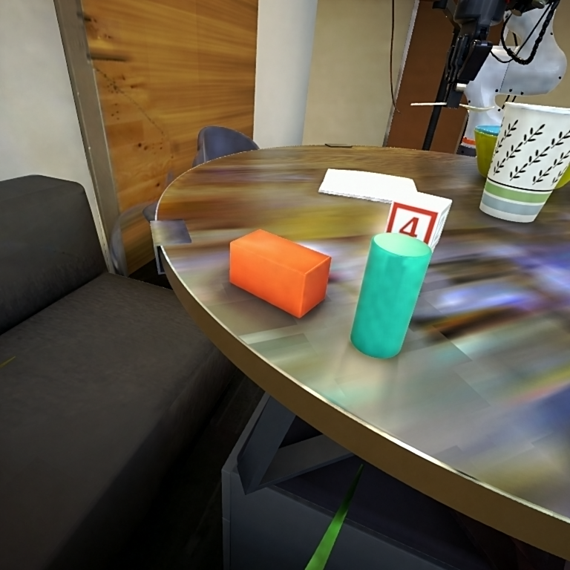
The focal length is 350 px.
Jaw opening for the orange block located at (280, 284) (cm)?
4.2 cm
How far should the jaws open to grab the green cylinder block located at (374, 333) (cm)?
2.7 cm
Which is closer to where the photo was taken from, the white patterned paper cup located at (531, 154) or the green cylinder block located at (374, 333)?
the green cylinder block
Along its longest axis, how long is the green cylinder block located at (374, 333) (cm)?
6.4 cm
